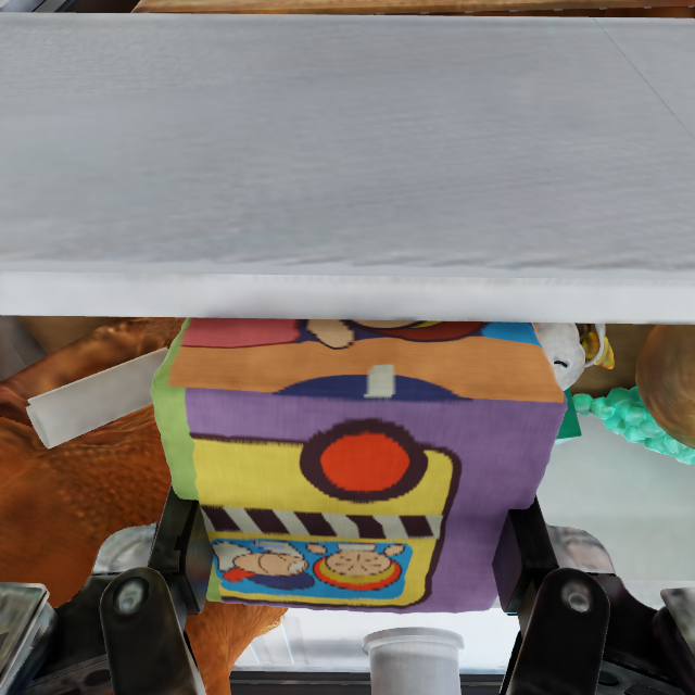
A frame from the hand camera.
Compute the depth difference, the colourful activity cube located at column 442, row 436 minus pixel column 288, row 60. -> approximately -7.3 cm
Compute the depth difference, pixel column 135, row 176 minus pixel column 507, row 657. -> approximately -15.0 cm
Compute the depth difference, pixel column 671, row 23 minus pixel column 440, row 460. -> approximately 9.4 cm
